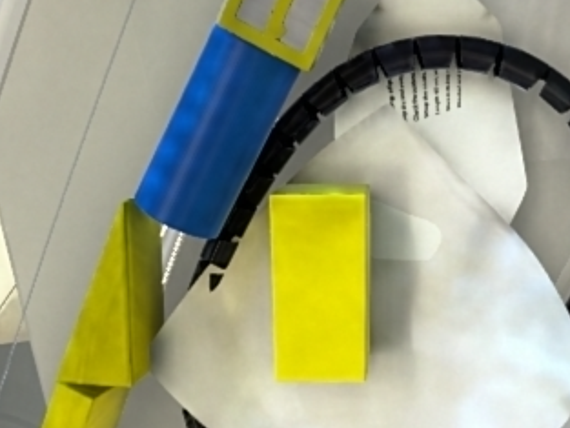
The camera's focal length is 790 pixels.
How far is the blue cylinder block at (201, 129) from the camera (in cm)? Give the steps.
Actual size: about 2.8 cm
Edges: (171, 114), (256, 157)
Apparent size = sqrt((256 - 171)^2 + (157 - 114)^2) = 95 px
Depth = focal length * actual size / apparent size = 790 * 2.8 / 95 = 23.3 cm
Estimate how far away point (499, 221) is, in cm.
26.1
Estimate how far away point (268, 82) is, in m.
0.23
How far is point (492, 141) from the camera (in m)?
0.26
